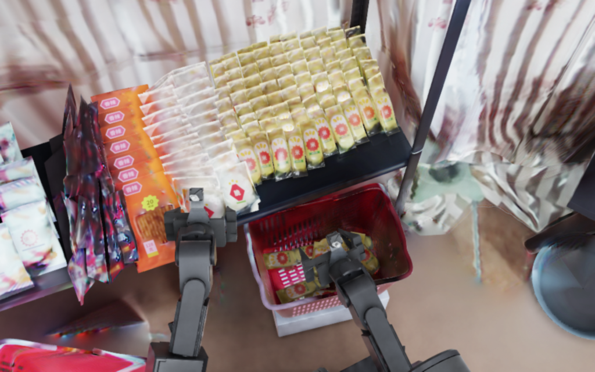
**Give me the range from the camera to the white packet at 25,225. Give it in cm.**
140cm

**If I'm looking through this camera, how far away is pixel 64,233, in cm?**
145cm

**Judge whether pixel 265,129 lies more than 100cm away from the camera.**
Yep

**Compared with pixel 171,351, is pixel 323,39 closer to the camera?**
Nope

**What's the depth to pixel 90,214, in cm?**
142cm

